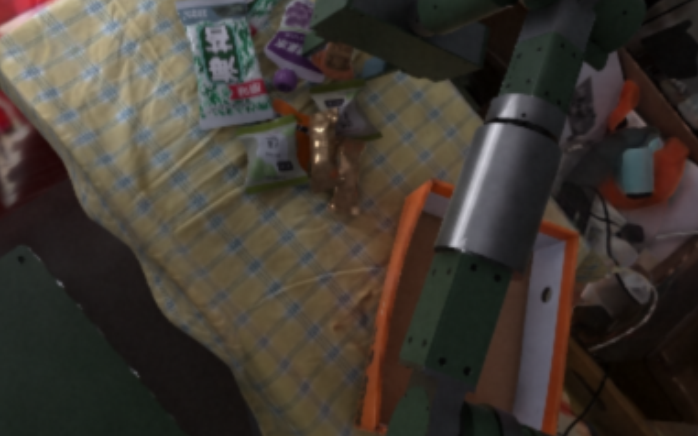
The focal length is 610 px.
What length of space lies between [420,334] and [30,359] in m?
0.75

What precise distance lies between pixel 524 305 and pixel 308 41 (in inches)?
15.00

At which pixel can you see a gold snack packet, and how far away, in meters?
(321, 121), 0.653 meters

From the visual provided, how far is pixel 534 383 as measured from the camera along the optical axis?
0.65 meters

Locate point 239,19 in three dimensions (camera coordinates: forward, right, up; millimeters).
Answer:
(654, -121, 219)

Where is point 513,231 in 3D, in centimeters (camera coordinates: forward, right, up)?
(37.7, 10.1, -0.8)

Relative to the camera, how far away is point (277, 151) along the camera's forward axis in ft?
2.03

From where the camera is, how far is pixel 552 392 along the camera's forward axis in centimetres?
61.4

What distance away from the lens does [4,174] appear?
37.07 inches

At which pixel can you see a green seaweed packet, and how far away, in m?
(237, 81), 0.642 m

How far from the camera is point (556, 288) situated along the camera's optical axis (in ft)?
2.17

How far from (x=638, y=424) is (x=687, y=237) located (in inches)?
14.89

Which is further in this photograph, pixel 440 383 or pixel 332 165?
pixel 332 165

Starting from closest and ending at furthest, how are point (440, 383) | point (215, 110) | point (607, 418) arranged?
point (440, 383)
point (215, 110)
point (607, 418)

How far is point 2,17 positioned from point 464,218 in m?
0.67

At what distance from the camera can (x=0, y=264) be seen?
36.01 inches

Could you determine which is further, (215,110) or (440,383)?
(215,110)

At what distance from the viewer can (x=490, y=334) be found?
37.4 cm

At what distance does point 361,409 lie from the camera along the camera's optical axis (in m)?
0.59

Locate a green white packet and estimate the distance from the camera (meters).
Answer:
[272,140], 0.621 meters
